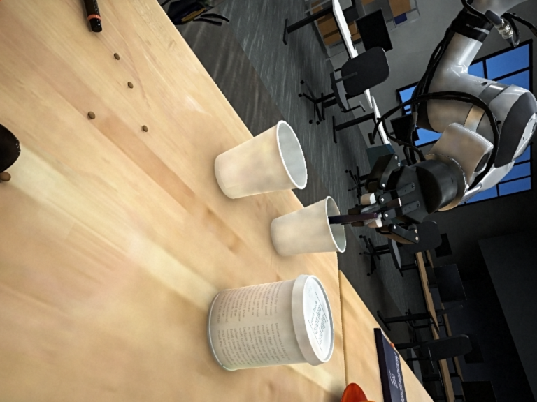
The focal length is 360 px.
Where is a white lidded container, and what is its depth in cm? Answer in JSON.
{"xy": [270, 335], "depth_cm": 29.9}
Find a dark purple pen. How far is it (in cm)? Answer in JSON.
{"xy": [343, 220], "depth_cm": 45.4}
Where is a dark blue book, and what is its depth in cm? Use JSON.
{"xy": [397, 394], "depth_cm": 89.7}
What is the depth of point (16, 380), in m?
0.183
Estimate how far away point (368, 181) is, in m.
0.473
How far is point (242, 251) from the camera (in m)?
0.421
